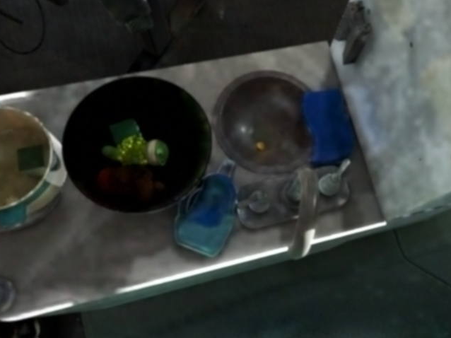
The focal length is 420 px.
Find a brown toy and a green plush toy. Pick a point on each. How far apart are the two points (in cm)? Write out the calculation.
Brown toy: pixel (133, 182), depth ≈ 50.8 cm
Green plush toy: pixel (126, 151), depth ≈ 51.0 cm
Gap in the image plane ≈ 3.9 cm
Depth gap = 51.0 − 50.8 = 0.2 cm
Straight-line distance = √(gap in the image plane² + depth gap²) = √(3.9² + 0.2²) = 3.9 cm
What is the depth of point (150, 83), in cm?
52.6
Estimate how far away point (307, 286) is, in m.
0.976
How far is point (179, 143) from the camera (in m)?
0.559
